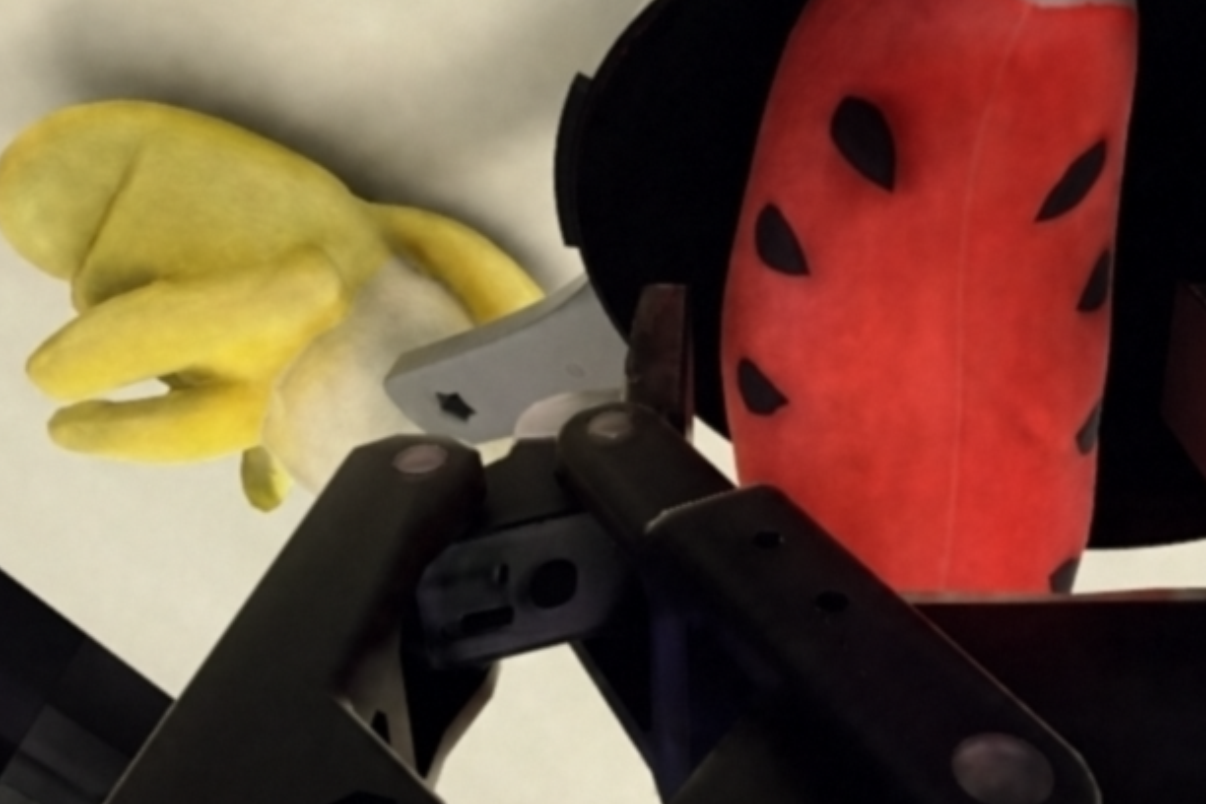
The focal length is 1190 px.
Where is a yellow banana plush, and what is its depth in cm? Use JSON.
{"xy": [211, 278], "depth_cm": 23.4}
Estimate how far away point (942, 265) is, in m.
0.134
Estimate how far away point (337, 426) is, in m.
0.241
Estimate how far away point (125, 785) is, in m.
0.077
